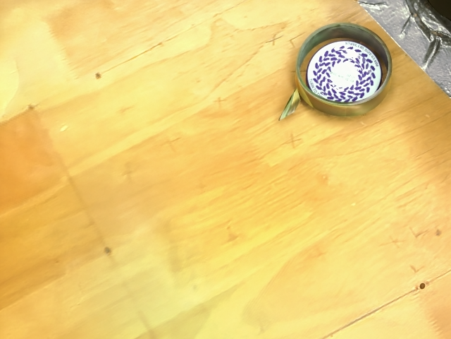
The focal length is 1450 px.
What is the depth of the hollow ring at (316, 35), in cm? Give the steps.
True size ≈ 8.2 cm
Edge pixels: (295, 72), (392, 66)
Size in the image = √((392 − 295)² + (72 − 66)²) = 97 px
Depth = focal length × true size ÷ size in the image = 1450 × 8.2 ÷ 97 = 122.6 cm
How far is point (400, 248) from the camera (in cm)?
118.7
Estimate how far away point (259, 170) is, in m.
1.22
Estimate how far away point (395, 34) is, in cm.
125.9
